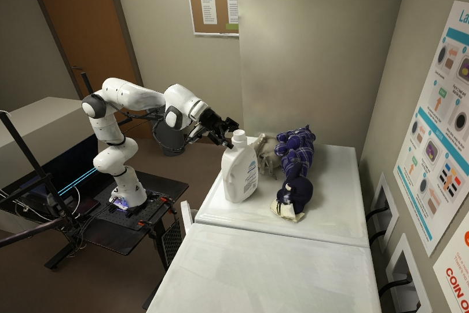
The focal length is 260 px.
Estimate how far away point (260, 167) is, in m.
1.29
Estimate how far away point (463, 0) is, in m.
0.69
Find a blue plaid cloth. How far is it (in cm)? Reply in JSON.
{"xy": [303, 137], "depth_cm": 125.3}
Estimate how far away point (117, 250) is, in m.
1.38
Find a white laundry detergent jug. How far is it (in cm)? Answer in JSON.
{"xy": [241, 171], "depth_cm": 104.0}
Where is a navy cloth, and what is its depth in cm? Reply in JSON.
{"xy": [297, 193], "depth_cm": 103.4}
